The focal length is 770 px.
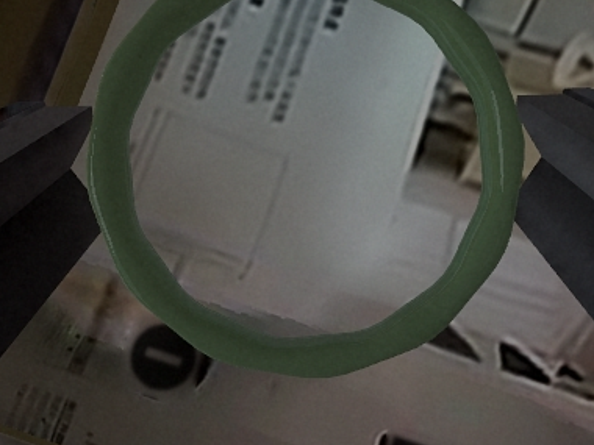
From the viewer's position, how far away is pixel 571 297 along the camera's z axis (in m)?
0.17

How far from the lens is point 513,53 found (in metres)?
0.18

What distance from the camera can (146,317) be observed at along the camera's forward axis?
0.561 ft

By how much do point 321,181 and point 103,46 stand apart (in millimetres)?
61

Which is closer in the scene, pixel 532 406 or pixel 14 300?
pixel 14 300

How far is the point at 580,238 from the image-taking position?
3.82 inches

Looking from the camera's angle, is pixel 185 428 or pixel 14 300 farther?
pixel 185 428

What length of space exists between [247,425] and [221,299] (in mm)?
28

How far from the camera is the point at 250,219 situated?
6.83 inches

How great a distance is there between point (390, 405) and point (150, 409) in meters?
0.05

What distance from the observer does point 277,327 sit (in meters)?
0.17

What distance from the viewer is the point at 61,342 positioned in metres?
0.17

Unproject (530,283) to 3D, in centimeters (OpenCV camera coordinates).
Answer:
(5.2, 1.4, 16.8)

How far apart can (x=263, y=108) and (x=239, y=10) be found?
25 millimetres

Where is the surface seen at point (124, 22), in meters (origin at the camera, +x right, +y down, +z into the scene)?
(-0.041, -0.048, 0.183)

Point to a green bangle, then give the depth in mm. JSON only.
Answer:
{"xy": [343, 358], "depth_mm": 119}

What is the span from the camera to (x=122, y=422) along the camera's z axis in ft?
0.55
